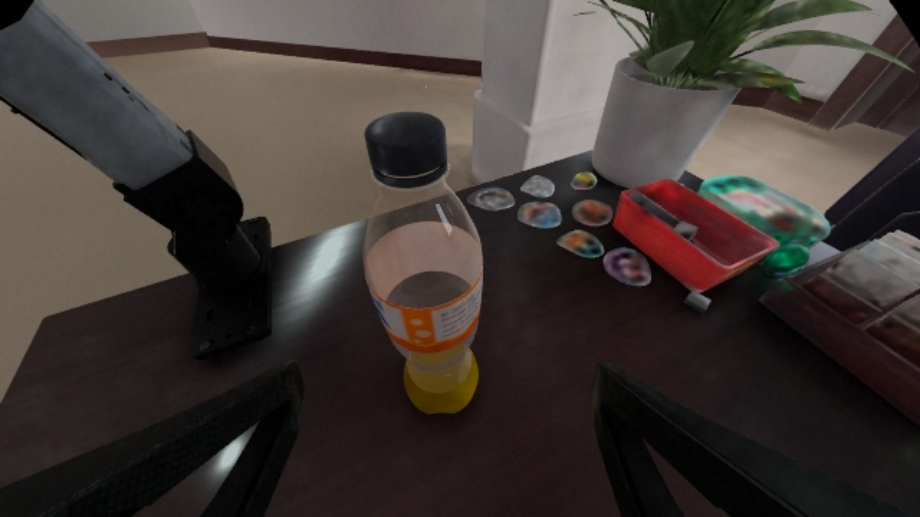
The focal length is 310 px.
Would the gripper still be short of pixel (702, 303) after advancing 30 centimeters in the direction it points? -> no
how much to nudge the hand left or right for the dark bottle cap
Measure in centimetres. -> 1.6 left
how much sideways and how much vertical for the gripper to target pixel (132, 117)
Measure in centimetres. -> 22.9 left; 8.4 up
From the fingertips, how far forward (along the gripper axis) is the clear soda bottle @ (442, 252)? Measure in centimetres. Just the number. -> 4.1
What's the horizontal offset of the red box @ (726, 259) from the tool tip in this view? Measure in centimetres. -> 33.2 right
